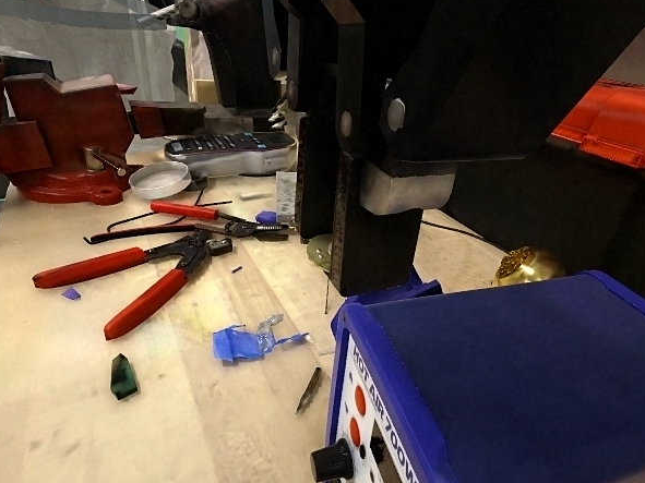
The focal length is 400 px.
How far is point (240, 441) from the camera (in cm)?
25.6
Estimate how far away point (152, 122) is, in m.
0.59
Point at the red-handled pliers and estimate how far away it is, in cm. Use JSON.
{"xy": [168, 289], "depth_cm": 36.5}
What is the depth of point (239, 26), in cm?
74.4
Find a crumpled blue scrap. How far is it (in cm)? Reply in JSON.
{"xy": [265, 343], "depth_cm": 32.0}
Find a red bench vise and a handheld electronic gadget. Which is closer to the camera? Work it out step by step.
Red bench vise: at (88, 149), depth ≈ 50.8 cm
Handheld electronic gadget: at (246, 152), depth ≈ 63.1 cm
Compare the depths: 50.8 < 63.1
Closer: red bench vise
